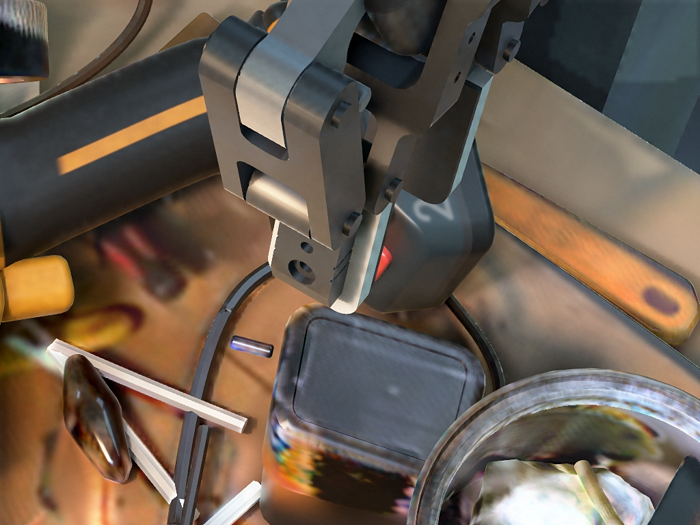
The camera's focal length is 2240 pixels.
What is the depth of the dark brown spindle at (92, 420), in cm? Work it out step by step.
True size ≈ 1.7 cm
Edge pixels: (71, 436), (118, 403)
Size in the image = √((118 − 71)² + (436 − 403)²) = 57 px
Distance from the camera = focal length × true size ÷ size in the image = 2240 × 1.7 ÷ 57 = 66.8 cm
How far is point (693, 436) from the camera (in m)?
0.56
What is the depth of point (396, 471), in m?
0.62
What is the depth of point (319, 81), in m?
0.37
